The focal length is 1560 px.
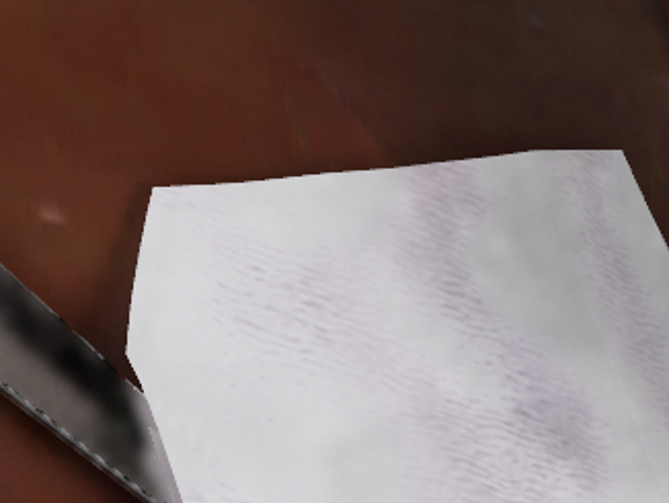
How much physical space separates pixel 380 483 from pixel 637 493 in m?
0.072

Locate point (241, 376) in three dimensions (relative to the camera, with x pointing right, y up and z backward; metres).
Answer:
(-0.016, -0.021, -0.262)

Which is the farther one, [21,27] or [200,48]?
[200,48]

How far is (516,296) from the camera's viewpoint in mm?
321

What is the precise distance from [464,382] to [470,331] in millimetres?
12

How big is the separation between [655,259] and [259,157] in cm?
11.4

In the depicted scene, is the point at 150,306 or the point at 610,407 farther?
the point at 610,407

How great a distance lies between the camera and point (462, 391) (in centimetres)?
30.0

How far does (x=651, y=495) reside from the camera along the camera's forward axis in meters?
0.323

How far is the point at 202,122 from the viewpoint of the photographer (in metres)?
0.285

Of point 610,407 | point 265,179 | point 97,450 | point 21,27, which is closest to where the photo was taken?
point 97,450

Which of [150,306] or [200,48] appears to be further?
[200,48]

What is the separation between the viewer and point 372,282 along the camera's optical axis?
29.5 cm

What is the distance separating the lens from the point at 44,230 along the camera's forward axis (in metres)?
0.250

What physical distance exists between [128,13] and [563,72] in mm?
127

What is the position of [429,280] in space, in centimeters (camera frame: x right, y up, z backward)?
(1.9, -0.6, -30.7)

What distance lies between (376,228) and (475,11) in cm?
7.9

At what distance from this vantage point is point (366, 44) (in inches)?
12.85

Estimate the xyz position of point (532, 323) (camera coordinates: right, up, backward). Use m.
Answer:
(0.040, -0.015, -0.321)

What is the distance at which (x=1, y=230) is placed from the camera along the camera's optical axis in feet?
0.802

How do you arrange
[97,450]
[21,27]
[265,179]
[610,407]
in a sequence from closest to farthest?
[97,450] < [21,27] < [265,179] < [610,407]

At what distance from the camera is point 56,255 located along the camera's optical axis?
0.820ft

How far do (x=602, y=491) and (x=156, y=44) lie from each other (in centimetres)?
12.3
